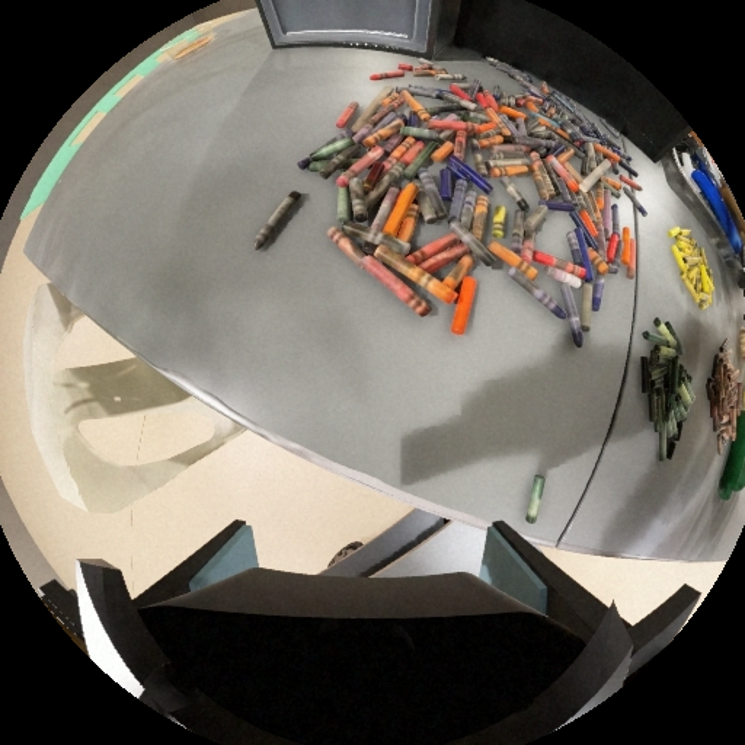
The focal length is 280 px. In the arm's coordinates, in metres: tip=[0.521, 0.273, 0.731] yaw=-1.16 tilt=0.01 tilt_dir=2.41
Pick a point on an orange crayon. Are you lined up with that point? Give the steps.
Orange crayon: at (492, 248)
Going straight down, the gripper lands at: (374, 404)
Offset right in the picture ≈ 0.078 m
Offset up in the picture ≈ 0.152 m
Picture right, in the arm's axes = (cos(yaw), sin(yaw)) = (cos(-1.16), sin(-1.16)) = (0.399, -0.917)
Picture up, in the arm's axes = (-sin(yaw), cos(yaw)) = (0.917, 0.399)
Move = offset right × picture right + offset up × picture up = 0.078 × (0.399, -0.917) + 0.152 × (0.917, 0.399) = (0.171, -0.011) m
Goal = tip + move = (0.521, 0.273) + (0.171, -0.011) = (0.692, 0.262) m
Distance to move = √(0.171² + (-0.011)²) = 0.171 m
Lined up (within 0.02 m)? 0.171 ≥ 0.02, so no
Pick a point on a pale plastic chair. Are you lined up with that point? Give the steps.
Pale plastic chair: at (92, 492)
Going straight down, the gripper lands at: (374, 404)
Offset right in the picture ≈ -0.381 m
Offset up in the picture ≈ -0.088 m
Picture right, in the arm's axes = (cos(yaw), sin(yaw)) = (cos(-1.16), sin(-1.16)) = (0.399, -0.917)
Picture up, in the arm's axes = (-sin(yaw), cos(yaw)) = (0.917, 0.399)
Move = offset right × picture right + offset up × picture up = -0.381 × (0.399, -0.917) + (-0.088) × (0.917, 0.399) = (-0.233, 0.314) m
Goal = tip + move = (0.521, 0.273) + (-0.233, 0.314) = (0.288, 0.587) m
Distance to move = √((-0.233)² + 0.314²) = 0.391 m
Lined up (within 0.02 m)? 0.391 ≥ 0.02, so no
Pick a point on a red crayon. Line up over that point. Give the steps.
Red crayon: at (581, 274)
Going straight down, the gripper lands at: (374, 404)
Offset right in the picture ≈ 0.154 m
Offset up in the picture ≈ 0.143 m
Picture right, in the arm's axes = (cos(yaw), sin(yaw)) = (cos(-1.16), sin(-1.16)) = (0.399, -0.917)
Picture up, in the arm's axes = (-sin(yaw), cos(yaw)) = (0.917, 0.399)
Move = offset right × picture right + offset up × picture up = 0.154 × (0.399, -0.917) + 0.143 × (0.917, 0.399) = (0.193, -0.084) m
Goal = tip + move = (0.521, 0.273) + (0.193, -0.084) = (0.714, 0.189) m
Distance to move = √(0.193² + (-0.084)²) = 0.210 m
Lined up already (within 0.02 m)? 0.210 ≥ 0.02, so no
